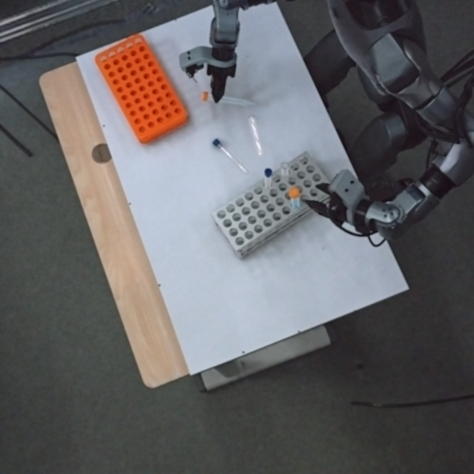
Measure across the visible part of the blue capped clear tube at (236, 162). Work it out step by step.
Physical size: about 9.9 cm
Edge pixels: (218, 144), (248, 174)
Apparent size = sqrt((248 - 218)^2 + (174 - 144)^2) = 42 px
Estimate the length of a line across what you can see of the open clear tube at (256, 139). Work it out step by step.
Physical size: about 10.0 cm
Edge pixels: (250, 115), (261, 156)
Apparent size = sqrt((261 - 250)^2 + (156 - 115)^2) = 42 px
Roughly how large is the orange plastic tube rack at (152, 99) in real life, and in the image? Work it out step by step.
Physical size: about 24.1 cm
Edge pixels: (117, 44), (166, 133)
Apparent size = sqrt((166 - 117)^2 + (133 - 44)^2) = 102 px
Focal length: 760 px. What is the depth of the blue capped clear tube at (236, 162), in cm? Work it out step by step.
Depth = focal length * physical size / apparent size = 760 * 9.9 / 42 = 179.1 cm
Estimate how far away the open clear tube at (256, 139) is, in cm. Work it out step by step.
Depth = focal length * physical size / apparent size = 760 * 10.0 / 42 = 181.0 cm
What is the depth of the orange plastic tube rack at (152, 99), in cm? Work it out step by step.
Depth = focal length * physical size / apparent size = 760 * 24.1 / 102 = 179.6 cm
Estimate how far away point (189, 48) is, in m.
1.777
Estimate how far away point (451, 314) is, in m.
2.225
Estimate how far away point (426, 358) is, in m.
2.200
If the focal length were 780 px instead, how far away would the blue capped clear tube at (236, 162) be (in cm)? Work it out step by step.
Depth = focal length * physical size / apparent size = 780 * 9.9 / 42 = 183.9 cm
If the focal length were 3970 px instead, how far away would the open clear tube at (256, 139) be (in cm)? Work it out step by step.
Depth = focal length * physical size / apparent size = 3970 * 10.0 / 42 = 945.2 cm
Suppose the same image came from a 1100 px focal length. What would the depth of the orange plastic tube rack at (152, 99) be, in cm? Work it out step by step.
Depth = focal length * physical size / apparent size = 1100 * 24.1 / 102 = 259.9 cm
